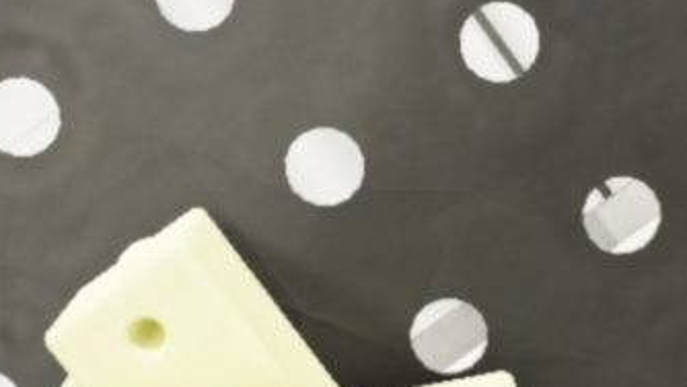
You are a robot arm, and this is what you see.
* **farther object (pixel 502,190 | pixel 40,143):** Pixel 40,143.
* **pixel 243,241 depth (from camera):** 10 cm.
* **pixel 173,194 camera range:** 10 cm.
